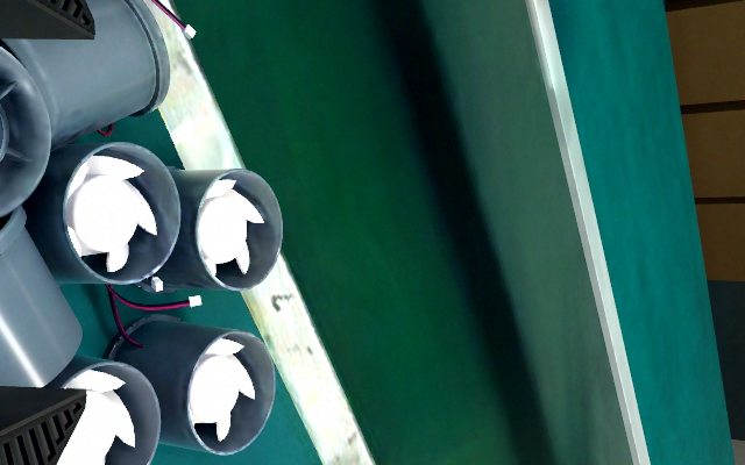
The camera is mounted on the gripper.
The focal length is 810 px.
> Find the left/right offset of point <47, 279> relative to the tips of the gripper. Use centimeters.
left 4
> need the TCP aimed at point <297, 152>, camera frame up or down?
up
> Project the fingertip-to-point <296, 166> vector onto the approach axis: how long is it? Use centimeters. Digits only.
28
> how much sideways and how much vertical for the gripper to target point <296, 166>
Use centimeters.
right 1, then up 3
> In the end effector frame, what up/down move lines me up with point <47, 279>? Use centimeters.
down 2
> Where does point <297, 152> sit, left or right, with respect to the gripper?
right
